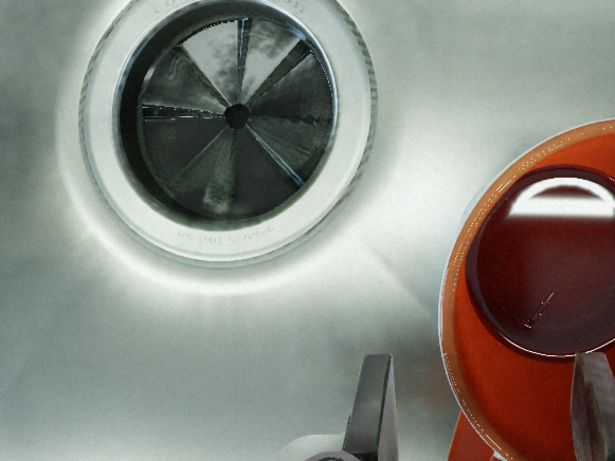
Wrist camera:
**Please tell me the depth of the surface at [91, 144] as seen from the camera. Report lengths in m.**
0.259 metres or so.

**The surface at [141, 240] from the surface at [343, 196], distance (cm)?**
Best guess: 8.2 centimetres.

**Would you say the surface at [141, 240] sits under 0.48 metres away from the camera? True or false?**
true

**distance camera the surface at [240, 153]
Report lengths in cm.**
Around 28.3 centimetres.

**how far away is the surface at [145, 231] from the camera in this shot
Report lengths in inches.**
That's 10.2 inches.

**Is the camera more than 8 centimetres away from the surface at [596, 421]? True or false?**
true

